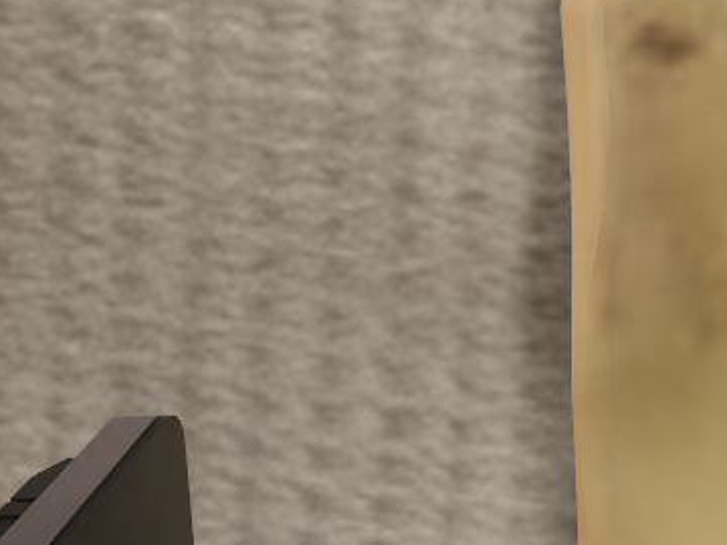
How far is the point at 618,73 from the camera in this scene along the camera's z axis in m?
0.16

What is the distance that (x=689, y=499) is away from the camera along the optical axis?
169 millimetres

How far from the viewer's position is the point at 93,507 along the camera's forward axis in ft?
0.40

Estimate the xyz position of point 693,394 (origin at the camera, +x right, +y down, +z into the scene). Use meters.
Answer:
(0.044, 0.016, 0.165)

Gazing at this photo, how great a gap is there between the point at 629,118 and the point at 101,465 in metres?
0.08

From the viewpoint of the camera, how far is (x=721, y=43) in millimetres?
153

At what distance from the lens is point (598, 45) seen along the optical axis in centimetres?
15.7

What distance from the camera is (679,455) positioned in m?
0.17

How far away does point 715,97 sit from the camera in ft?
0.51

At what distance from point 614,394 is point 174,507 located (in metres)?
0.06

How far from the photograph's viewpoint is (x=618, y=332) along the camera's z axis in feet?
0.54

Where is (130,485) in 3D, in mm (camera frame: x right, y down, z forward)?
(-23, 21, 130)

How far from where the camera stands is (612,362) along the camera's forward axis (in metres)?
0.17

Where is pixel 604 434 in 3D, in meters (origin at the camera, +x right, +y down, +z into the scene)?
(0.032, 0.022, 0.169)

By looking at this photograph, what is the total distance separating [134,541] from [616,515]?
71 mm
